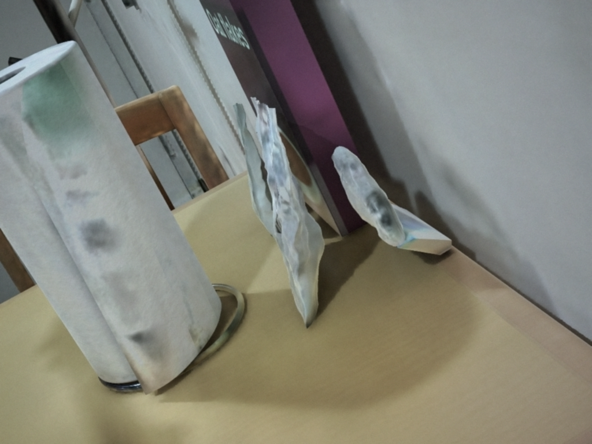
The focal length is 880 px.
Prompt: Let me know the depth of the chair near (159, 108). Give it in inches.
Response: Approx. 52.3 in.

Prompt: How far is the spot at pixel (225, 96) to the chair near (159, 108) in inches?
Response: Approx. 14.3 in.

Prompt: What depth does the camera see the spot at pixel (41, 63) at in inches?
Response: Approx. 28.2 in.

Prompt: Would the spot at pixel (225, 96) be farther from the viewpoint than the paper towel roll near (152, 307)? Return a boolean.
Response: True

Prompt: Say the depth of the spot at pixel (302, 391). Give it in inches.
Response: Approx. 26.8 in.

